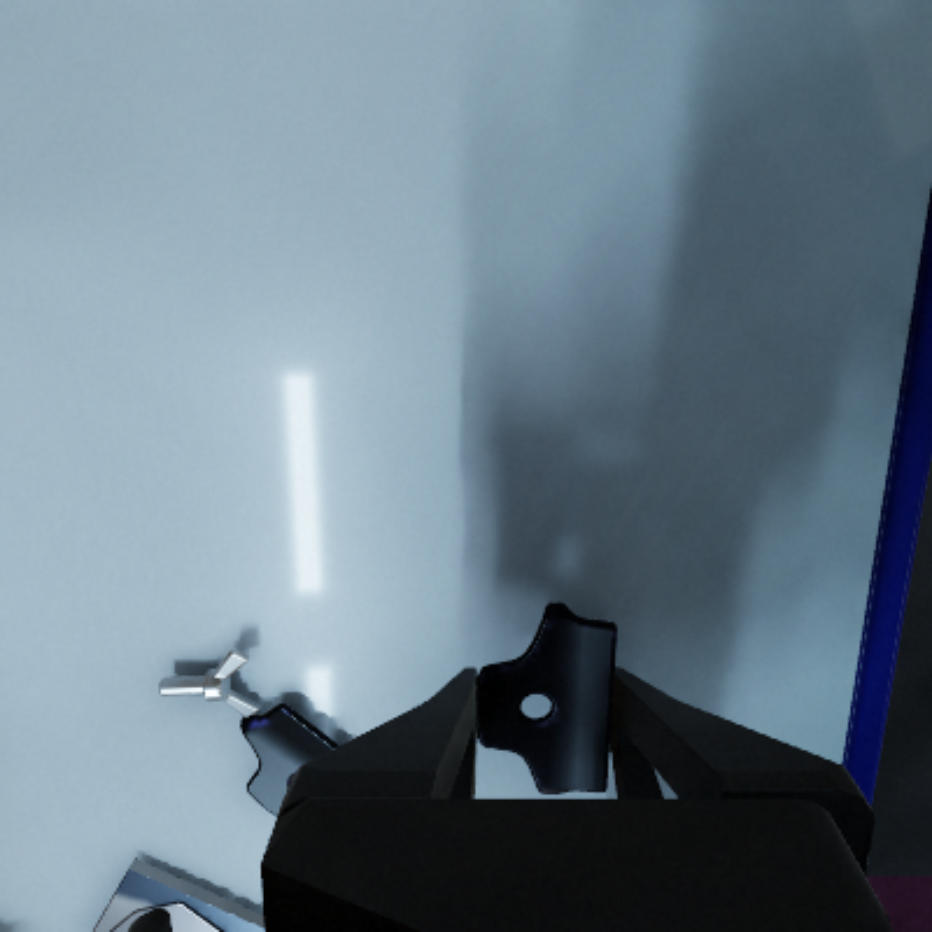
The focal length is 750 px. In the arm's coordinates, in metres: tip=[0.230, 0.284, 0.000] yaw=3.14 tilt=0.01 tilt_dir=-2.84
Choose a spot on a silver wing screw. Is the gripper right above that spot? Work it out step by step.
Silver wing screw: pixel (245, 707)
Spot straight below the gripper: (536, 636)
Gap right in the image ≈ -0.078 m
Gap up in the image ≈ -0.018 m
Image right, in the arm's axes = (cos(yaw), sin(yaw)) = (cos(3.14), sin(3.14)) = (-1.000, 0.002)
Image up, in the arm's axes = (-sin(yaw), cos(yaw)) = (-0.002, -1.000)
Move = gap right * image right + gap up * image up = -0.078 * (-1.000, 0.002) + (-0.018) * (-0.002, -1.000) = (0.078, 0.018) m
Goal = tip + move = (0.230, 0.284) + (0.078, 0.018) = (0.308, 0.302) m
Distance to move = sqrt(0.078^2 + 0.018^2) = 0.080 m
Lined up (within 0.02 m)? 0.080 >= 0.02, so no
